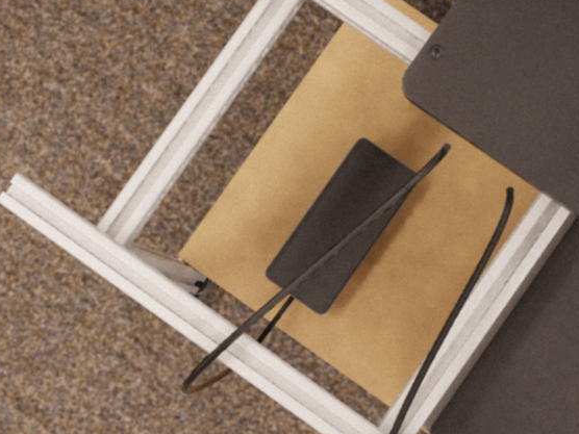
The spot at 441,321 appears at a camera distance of 108 cm.
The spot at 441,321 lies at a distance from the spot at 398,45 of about 39 cm.
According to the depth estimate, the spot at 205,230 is 110 cm from the camera.
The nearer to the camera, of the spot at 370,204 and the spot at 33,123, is the spot at 370,204.
